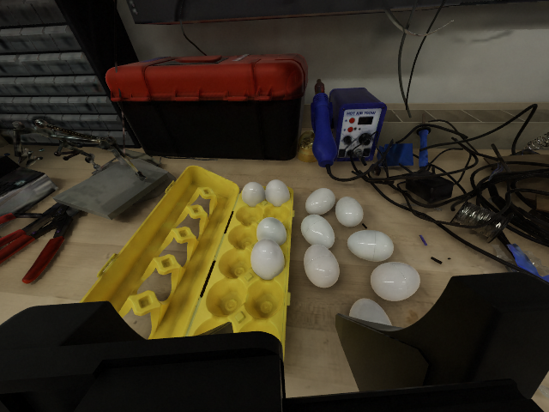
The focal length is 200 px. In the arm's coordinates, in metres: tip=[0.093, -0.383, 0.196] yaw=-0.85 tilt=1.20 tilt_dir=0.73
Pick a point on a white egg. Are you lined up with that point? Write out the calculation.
White egg: pixel (270, 264)
Going straight down, the gripper lands at: (287, 360)
Error right in the image ≈ -0.013 m
Error up in the image ≈ 0.087 m
Image right, in the arm's axes = (cos(yaw), sin(yaw)) = (cos(-0.85), sin(-0.85)) = (0.660, -0.751)
Image up, in the arm's axes = (-sin(yaw), cos(yaw)) = (0.751, 0.660)
Move = error right × image right + error up × image up = -0.013 × (0.660, -0.751) + 0.087 × (0.751, 0.660) = (0.057, 0.067) m
Target = tip + move = (0.093, -0.383) + (0.057, 0.067) = (0.150, -0.316) m
Distance to move = √(0.057² + 0.067²) = 0.088 m
Lined up (within 0.02 m)? 0.088 ≥ 0.02, so no
